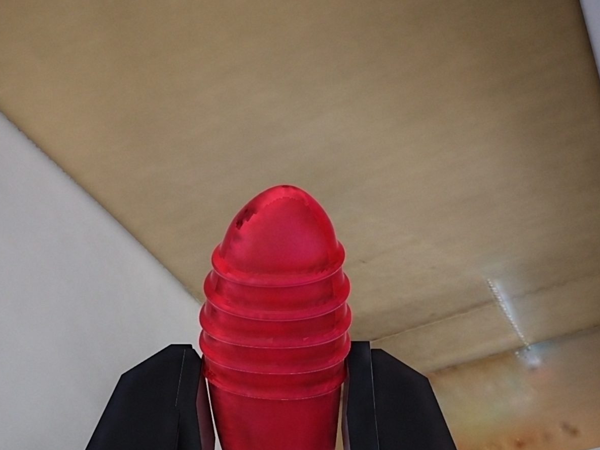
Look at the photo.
[request] Roughly how far is pixel (375, 133) from pixel (355, 214) in the actual scene?
(A) 2 cm
(B) 7 cm
(C) 13 cm
(D) 3 cm
[reply] (D) 3 cm
[request] Judging from the image, how far is pixel (567, 148) from pixel (306, 279)?
(A) 7 cm
(B) 14 cm
[reply] (B) 14 cm
[request] Compared with pixel (355, 214), is pixel (329, 16) farther from the camera?
(A) Yes
(B) No
[reply] (B) No
[request] How far does pixel (468, 41) lie from the point of view of this shot?
(A) 29 cm
(B) 18 cm
[reply] (B) 18 cm
